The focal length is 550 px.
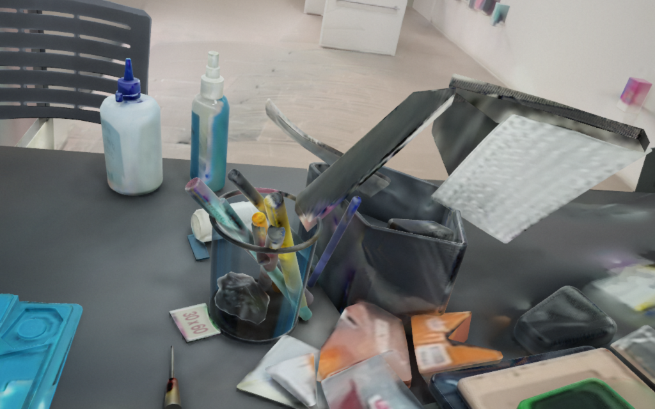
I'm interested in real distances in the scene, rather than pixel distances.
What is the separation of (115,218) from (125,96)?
0.12 meters

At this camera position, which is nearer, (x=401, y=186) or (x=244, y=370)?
(x=244, y=370)

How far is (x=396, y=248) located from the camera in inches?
17.70

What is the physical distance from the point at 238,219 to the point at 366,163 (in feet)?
0.35

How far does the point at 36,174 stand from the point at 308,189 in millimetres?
351

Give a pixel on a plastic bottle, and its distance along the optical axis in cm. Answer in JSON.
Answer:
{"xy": [211, 167], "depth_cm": 61.6}

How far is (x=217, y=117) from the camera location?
1.927 ft

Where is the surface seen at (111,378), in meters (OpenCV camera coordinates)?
(-0.155, 0.125, 0.397)

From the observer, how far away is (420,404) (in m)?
0.40

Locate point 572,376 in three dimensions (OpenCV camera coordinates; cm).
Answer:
(19.4, 13.6, 43.9)

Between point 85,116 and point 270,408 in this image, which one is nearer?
point 270,408

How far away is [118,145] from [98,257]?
0.12m

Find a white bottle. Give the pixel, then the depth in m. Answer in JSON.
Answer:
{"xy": [128, 154], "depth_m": 0.572}

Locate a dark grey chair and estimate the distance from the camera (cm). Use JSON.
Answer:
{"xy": [114, 33], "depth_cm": 113.7}

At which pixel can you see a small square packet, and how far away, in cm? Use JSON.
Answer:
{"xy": [189, 320], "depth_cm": 45.6}

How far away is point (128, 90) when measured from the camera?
1.821 feet

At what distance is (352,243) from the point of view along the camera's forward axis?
465mm

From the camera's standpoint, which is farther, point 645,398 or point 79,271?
point 79,271

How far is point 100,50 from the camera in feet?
3.77

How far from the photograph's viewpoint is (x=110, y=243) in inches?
20.75

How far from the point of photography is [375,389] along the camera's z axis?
408 millimetres
